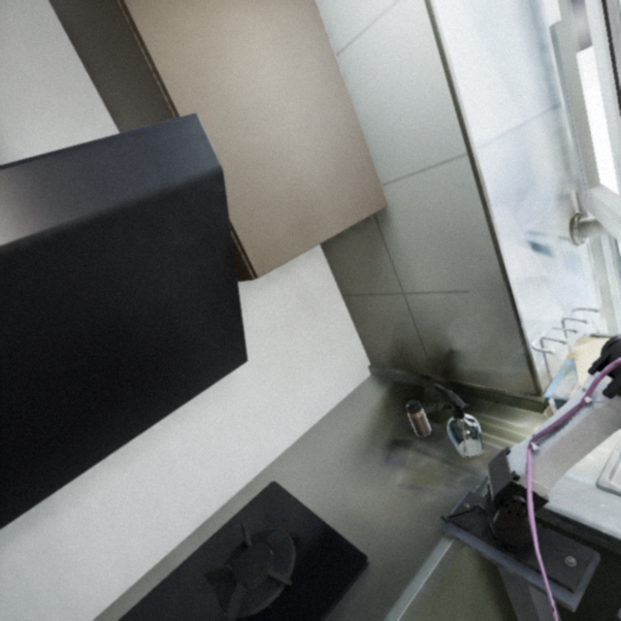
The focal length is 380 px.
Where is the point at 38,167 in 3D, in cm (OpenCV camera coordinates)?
(-34.4, -18.1, 47.5)

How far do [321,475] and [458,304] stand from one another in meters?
0.574

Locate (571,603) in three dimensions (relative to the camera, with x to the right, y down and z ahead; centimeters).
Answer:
(36.9, 41.4, 53.3)

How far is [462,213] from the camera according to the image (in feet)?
2.641

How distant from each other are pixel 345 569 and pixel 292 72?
100.0 centimetres

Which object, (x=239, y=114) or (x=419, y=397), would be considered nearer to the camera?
(x=239, y=114)

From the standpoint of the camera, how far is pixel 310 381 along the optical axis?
1230 millimetres

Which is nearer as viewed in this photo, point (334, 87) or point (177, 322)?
point (177, 322)

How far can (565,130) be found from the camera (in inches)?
36.86

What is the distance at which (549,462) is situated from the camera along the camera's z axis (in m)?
0.543

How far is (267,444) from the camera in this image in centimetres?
114.4

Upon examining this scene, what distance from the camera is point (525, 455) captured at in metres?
0.567

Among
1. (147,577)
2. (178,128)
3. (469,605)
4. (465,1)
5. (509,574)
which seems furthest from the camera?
(147,577)

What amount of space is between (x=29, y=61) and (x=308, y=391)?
3.545ft

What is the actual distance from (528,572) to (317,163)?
2.711 ft

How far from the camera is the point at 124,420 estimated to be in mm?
809

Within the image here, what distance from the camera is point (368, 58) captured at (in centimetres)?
78.9
